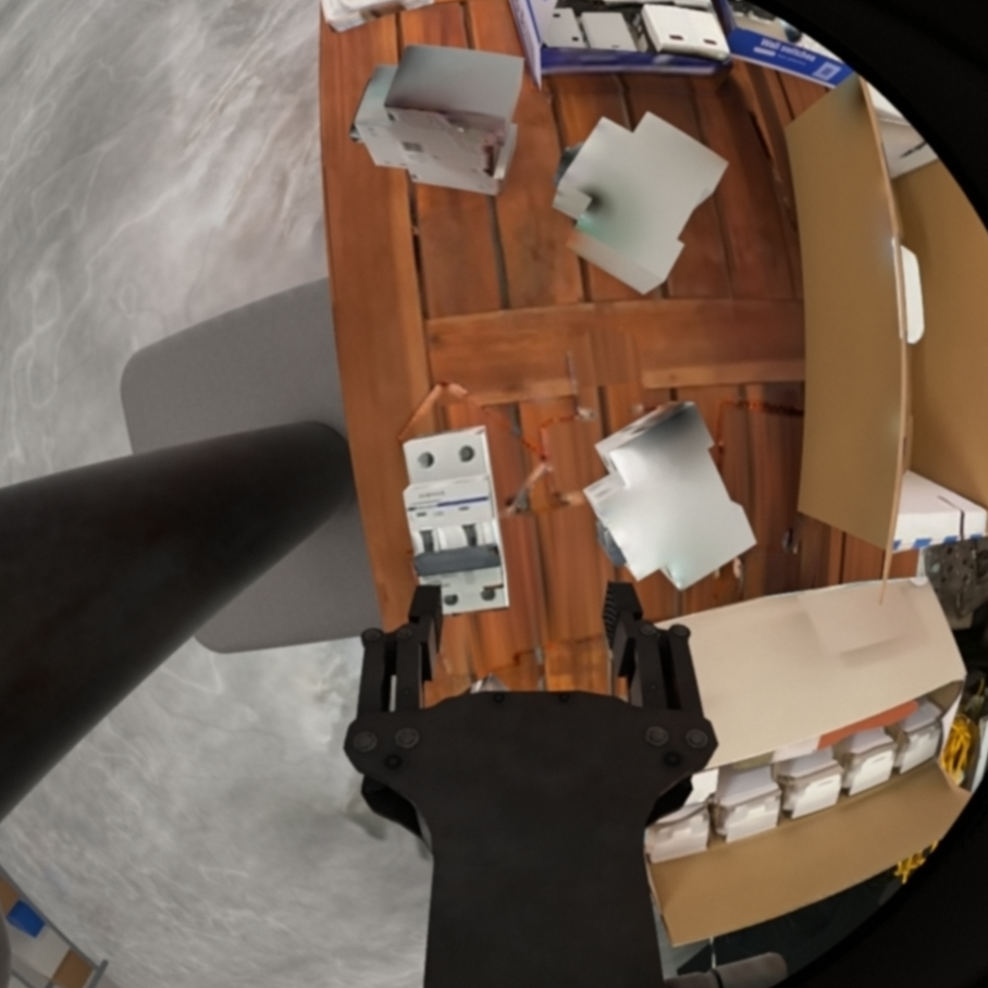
right of the claw: the circuit breaker at pixel (466, 493)? (Y/N)

N

right of the claw: the spot at (828, 227)? (Y/N)

Y

right of the claw: the spot at (900, 711)? (Y/N)

Y

right of the claw: the spot at (295, 526)? (Y/N)

N

How much does the wrist need to advance for the fingertips to be even with the circuit breaker at pixel (466, 493)? Round it. Say it as you would aloud.

six centimetres

The circuit breaker at pixel (466, 493): does the gripper go up or down in its camera picture to point straight at it?

up

How much approach distance remains between the fingertips and the spot at (295, 526)? Round it. Say it as you would aloud.

twenty-one centimetres

